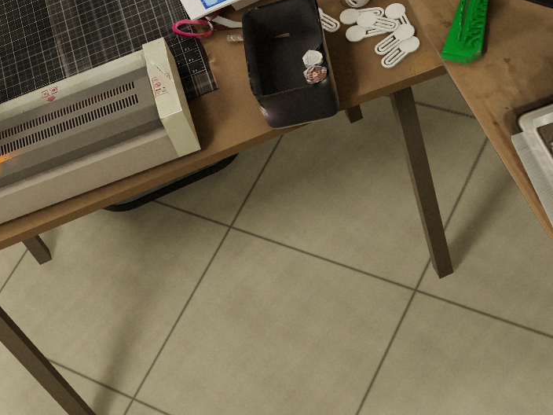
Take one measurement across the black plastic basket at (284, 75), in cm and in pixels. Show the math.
Physical size ≈ 19.7 cm
Opposite edges: (274, 1), (301, 124)
Size in the image = sqrt((301 - 274)^2 + (124 - 1)^2) = 126 px
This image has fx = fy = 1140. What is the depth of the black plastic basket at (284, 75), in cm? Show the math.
Depth = focal length * physical size / size in the image = 1140 * 19.7 / 126 = 178.2 cm
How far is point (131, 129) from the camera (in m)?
1.670
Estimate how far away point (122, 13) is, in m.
1.945
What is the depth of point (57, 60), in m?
1.926
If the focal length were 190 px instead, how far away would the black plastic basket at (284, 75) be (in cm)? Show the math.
Depth = focal length * physical size / size in the image = 190 * 19.7 / 126 = 29.7 cm
